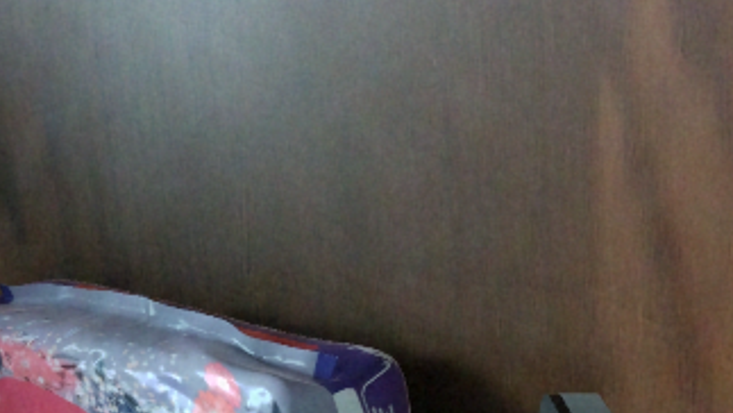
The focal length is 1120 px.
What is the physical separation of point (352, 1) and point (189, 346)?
89 mm

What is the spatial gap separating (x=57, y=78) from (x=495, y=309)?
0.144 meters

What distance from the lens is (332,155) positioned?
278mm

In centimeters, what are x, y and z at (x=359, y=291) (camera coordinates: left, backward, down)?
(0.2, -28.3, 2.2)

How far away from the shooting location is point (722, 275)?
237mm

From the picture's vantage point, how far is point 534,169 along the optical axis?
0.253m

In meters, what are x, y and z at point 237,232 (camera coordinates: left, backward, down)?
(0.035, -0.298, 0.007)

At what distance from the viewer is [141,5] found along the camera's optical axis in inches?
11.69

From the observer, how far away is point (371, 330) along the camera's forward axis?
0.284 metres

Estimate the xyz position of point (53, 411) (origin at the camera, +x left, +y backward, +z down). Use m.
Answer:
(0.079, -0.276, 0.052)

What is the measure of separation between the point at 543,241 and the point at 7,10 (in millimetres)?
171

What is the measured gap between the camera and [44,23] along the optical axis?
1.036 feet

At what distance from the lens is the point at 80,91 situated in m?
0.315

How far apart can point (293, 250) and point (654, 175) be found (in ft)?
0.314

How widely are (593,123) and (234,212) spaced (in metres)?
0.101

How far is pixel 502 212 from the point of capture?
0.849 feet

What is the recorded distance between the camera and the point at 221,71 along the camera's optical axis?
0.289 meters
